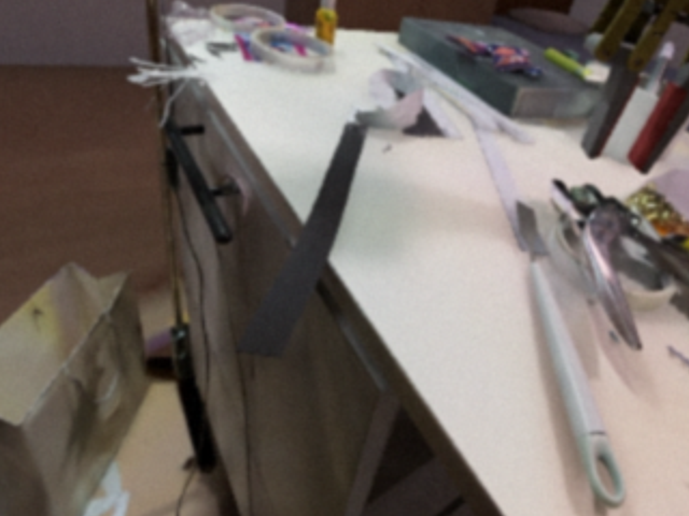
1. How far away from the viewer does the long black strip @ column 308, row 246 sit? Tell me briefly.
About 25 cm.
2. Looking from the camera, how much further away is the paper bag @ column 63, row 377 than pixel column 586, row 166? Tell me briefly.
The paper bag @ column 63, row 377 is farther by 32 cm.
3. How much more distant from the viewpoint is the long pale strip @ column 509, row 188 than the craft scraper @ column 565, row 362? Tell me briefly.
Around 13 cm deeper.
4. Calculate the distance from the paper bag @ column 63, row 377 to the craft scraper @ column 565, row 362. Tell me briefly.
The distance is about 69 cm.
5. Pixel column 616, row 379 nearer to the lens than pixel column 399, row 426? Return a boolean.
True
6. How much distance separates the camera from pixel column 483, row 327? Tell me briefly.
Around 22 cm.
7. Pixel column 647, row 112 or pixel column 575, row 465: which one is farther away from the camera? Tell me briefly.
Pixel column 647, row 112 is farther.
